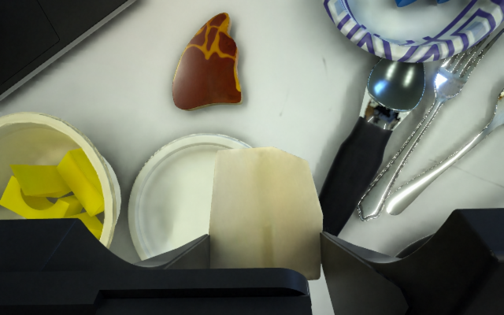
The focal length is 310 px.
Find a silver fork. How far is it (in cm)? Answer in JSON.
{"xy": [447, 87], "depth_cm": 25.6}
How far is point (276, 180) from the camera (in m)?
0.164
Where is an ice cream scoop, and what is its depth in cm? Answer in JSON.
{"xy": [345, 174], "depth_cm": 25.0}
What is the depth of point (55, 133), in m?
0.270
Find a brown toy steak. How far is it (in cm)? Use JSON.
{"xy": [205, 53], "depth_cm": 27.9}
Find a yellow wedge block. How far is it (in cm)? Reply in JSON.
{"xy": [40, 185], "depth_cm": 26.8}
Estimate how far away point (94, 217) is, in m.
0.295
